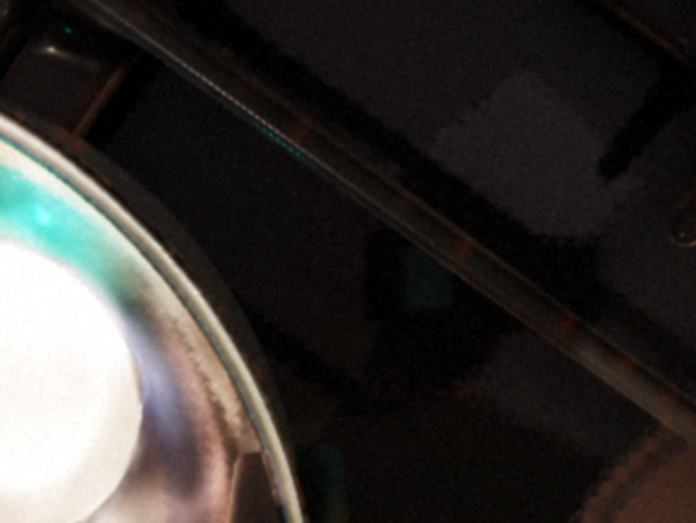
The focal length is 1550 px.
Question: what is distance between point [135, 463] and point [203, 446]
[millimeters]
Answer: 16 mm

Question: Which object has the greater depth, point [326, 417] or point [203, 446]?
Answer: point [326, 417]

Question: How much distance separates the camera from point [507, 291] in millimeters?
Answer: 234 mm

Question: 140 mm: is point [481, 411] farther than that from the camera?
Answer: yes

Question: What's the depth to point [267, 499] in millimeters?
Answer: 177 mm

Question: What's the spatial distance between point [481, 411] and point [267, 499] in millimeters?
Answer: 121 mm

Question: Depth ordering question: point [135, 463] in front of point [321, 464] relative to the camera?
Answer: no

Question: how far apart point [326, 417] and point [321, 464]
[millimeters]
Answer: 110 mm

